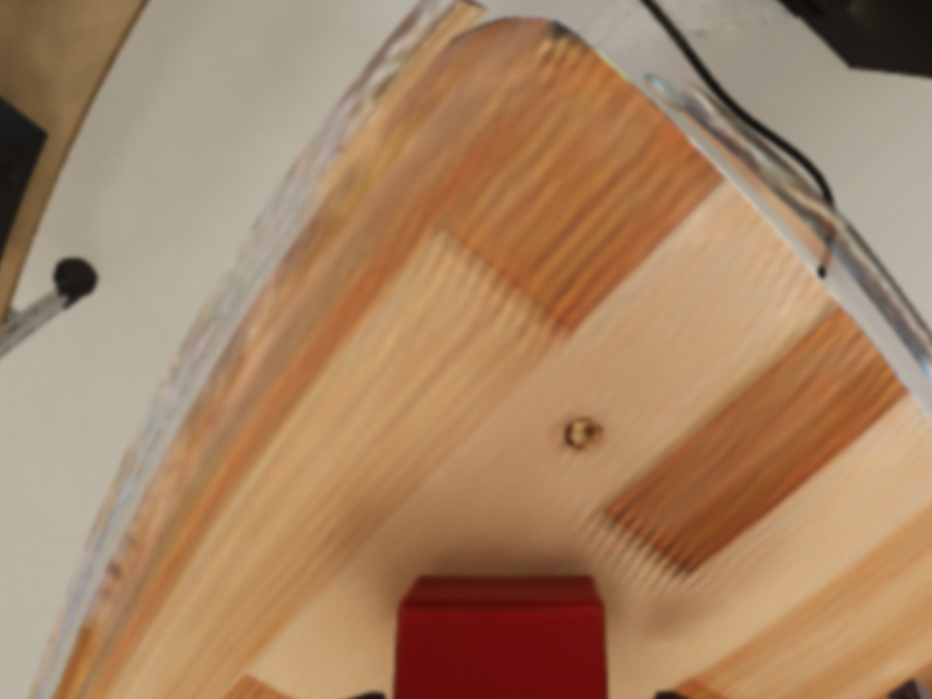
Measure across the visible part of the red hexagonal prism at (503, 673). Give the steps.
Real span ≈ 4.0 cm
Edge pixels: (395, 673), (607, 673)
Span in the image = 607 - 395 = 212 px
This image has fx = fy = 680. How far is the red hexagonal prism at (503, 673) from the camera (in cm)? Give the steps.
Depth = focal length × real span / span in the image = 680 × 4.0 / 212 = 12.8 cm
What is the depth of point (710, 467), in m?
0.135
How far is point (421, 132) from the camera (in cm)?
10.0
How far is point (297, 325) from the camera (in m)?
0.118
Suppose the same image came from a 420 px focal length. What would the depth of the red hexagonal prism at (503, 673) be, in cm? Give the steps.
Depth = focal length × real span / span in the image = 420 × 4.0 / 212 = 7.9 cm
